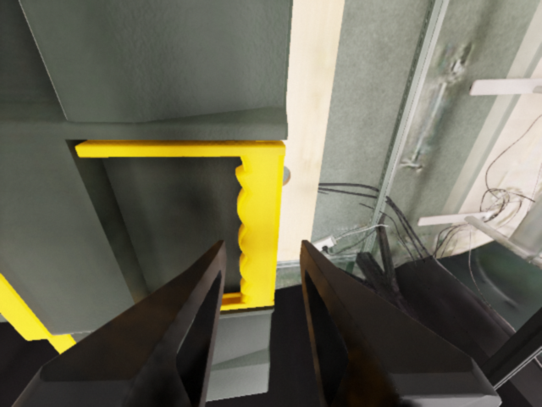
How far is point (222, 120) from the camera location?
0.088 metres

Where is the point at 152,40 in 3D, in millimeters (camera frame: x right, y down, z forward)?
(-38, -53, 73)

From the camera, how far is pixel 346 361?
0.280 feet

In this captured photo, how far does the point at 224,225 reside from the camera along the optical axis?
0.129 meters

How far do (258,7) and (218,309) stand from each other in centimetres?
11.6

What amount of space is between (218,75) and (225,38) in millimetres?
12

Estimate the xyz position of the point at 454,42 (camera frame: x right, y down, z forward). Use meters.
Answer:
(0.771, -0.675, 0.941)

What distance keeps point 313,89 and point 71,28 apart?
38.4 centimetres

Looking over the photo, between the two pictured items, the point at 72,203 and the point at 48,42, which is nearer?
the point at 48,42

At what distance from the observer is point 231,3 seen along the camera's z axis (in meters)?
0.073

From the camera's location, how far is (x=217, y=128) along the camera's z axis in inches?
3.43

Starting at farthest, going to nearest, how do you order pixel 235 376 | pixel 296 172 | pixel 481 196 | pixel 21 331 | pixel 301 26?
pixel 481 196 > pixel 296 172 > pixel 301 26 > pixel 235 376 > pixel 21 331

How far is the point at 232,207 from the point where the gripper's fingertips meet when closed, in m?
0.029

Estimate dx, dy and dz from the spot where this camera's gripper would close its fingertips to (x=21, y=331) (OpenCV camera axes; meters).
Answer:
(-0.138, 0.049, 0.011)

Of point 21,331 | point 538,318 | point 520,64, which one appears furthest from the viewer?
point 520,64

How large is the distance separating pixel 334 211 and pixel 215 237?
1.247 metres

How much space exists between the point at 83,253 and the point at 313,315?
4.39 inches

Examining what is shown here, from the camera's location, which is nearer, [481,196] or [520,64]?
[520,64]

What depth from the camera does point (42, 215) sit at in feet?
0.312

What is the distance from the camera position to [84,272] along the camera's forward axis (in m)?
0.113

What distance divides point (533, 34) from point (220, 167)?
1614 mm

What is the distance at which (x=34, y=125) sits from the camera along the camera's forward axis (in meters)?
0.078

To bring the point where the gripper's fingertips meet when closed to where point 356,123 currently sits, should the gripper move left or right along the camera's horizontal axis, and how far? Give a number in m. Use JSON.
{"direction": "right", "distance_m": 0.411}

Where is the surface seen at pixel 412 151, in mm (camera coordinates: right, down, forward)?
(747, -274, 1178)

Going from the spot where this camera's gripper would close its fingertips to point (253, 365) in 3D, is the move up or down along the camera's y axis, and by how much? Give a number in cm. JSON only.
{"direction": "down", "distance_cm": 11.2}

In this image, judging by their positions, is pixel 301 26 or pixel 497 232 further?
pixel 497 232

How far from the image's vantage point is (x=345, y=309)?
0.059m
